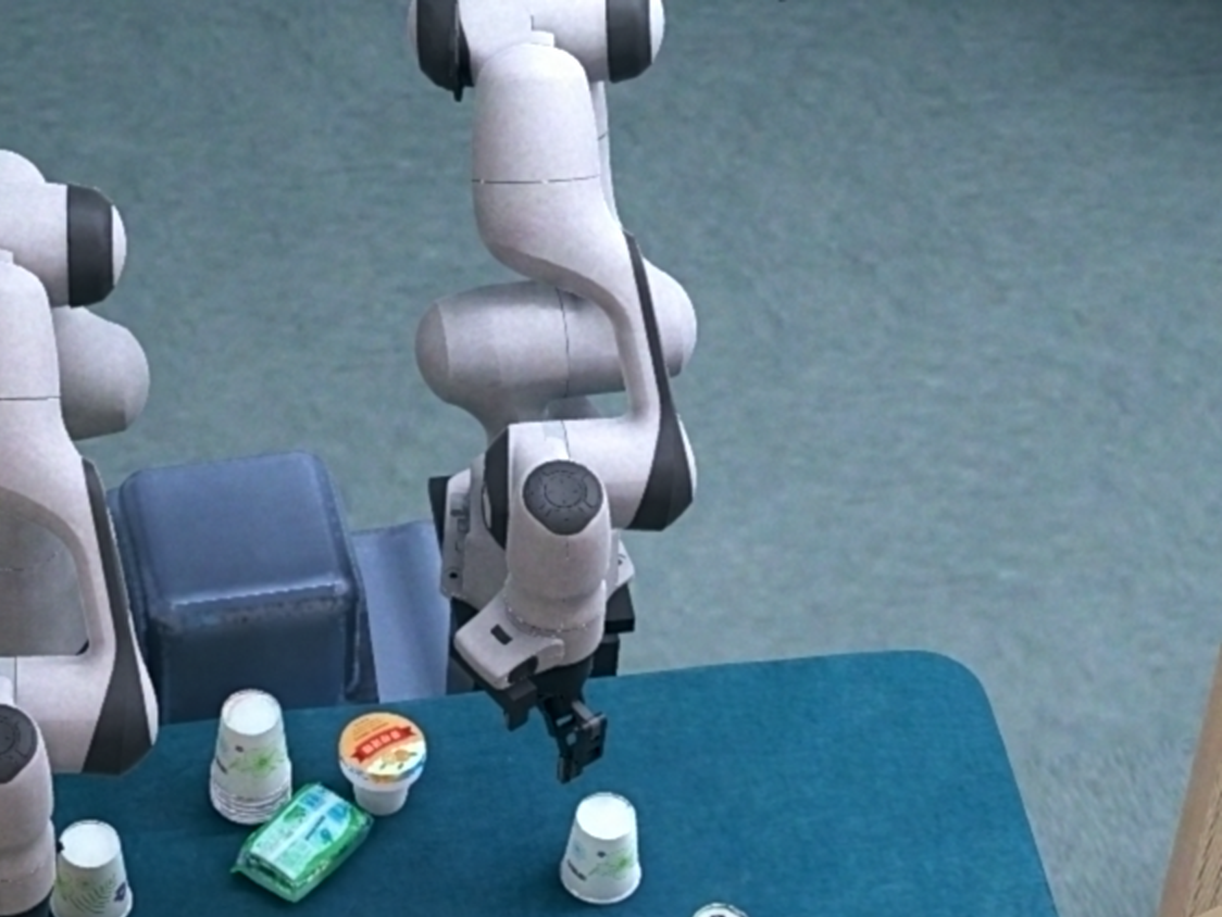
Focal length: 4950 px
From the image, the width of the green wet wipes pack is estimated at 0.07 metres.
